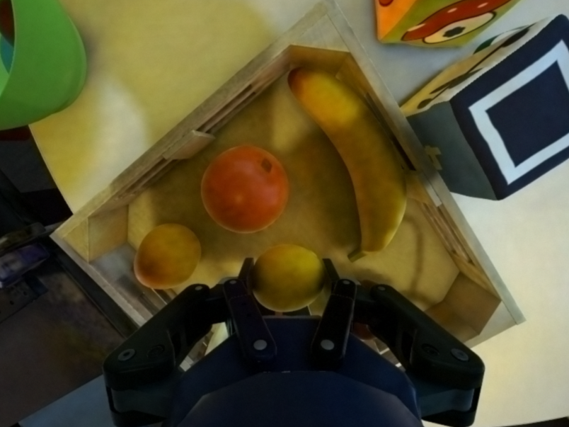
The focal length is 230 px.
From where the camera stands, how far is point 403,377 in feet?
0.271

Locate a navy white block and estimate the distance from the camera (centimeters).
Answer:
(487, 115), 13.4 centimeters

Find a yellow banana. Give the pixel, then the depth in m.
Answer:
(342, 109), 0.172 m

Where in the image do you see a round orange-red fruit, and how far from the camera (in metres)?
(236, 192), 0.160 metres

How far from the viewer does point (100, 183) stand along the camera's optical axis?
234mm

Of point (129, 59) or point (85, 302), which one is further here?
point (85, 302)

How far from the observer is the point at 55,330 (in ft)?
1.066

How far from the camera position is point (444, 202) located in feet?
0.580

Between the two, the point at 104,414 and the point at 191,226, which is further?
the point at 104,414

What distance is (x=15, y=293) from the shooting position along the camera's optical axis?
0.974 feet

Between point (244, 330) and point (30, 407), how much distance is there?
521 millimetres

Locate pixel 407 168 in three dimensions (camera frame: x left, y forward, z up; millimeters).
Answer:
(-103, 192, 38)

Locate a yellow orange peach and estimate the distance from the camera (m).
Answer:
(156,269), 0.189 m

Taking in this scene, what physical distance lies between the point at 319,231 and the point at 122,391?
18.6 centimetres

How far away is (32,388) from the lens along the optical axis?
35.2cm

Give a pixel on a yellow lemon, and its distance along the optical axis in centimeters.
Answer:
(301, 277), 15.7 centimeters

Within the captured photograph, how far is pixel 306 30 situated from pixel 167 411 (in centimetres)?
20.9

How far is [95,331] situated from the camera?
1.062 feet

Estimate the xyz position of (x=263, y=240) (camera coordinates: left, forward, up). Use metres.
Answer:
(0.021, 0.241, -0.026)

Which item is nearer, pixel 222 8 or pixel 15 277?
pixel 222 8

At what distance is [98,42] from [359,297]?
29.8cm

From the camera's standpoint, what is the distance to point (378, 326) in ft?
0.435
